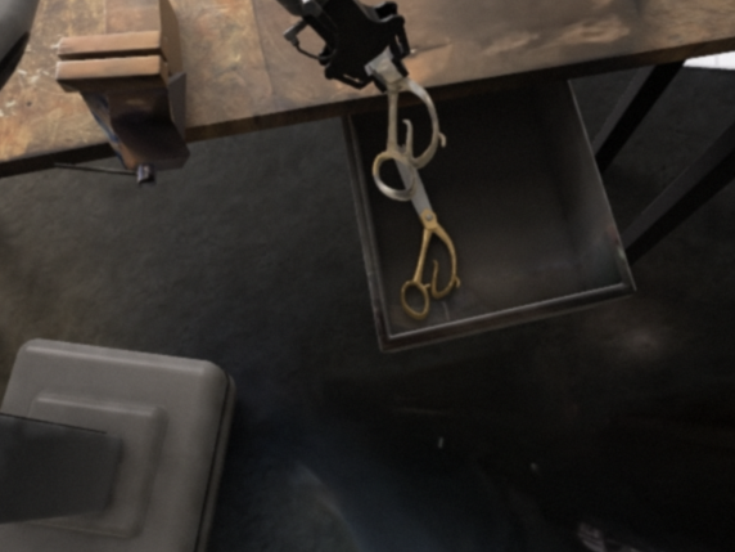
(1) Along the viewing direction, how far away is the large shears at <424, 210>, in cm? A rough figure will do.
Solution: 90cm
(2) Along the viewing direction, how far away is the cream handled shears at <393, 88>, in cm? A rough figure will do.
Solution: 64cm
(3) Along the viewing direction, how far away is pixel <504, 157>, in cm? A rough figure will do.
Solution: 94cm
